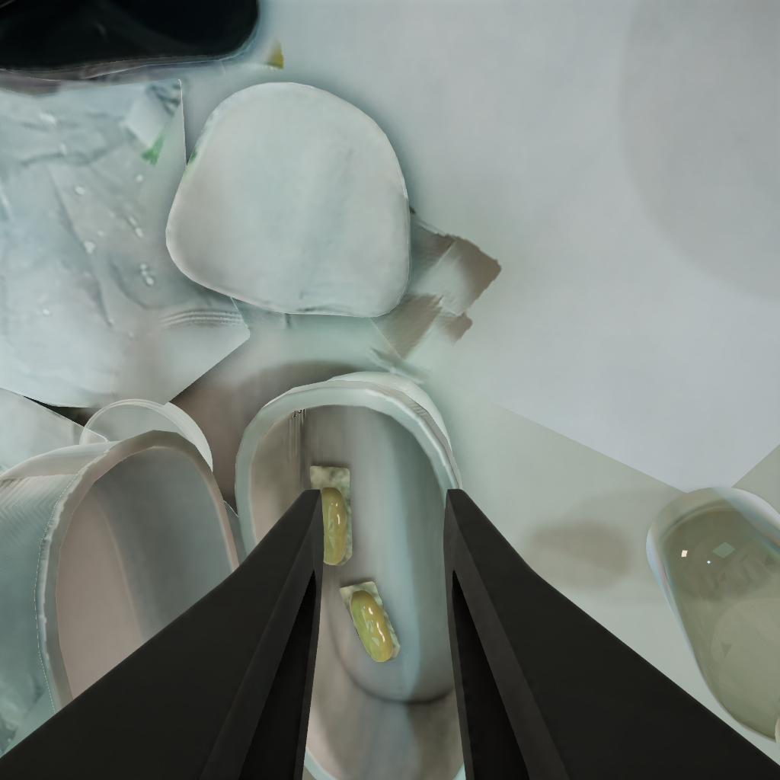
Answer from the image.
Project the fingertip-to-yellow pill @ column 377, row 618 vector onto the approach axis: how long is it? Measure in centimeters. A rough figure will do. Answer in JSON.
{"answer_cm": 6}
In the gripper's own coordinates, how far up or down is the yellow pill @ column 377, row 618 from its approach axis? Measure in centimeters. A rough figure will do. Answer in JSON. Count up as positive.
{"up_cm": -10}
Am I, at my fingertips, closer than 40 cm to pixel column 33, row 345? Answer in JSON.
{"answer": true}
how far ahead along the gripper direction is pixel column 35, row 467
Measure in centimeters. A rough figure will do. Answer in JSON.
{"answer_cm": 2}
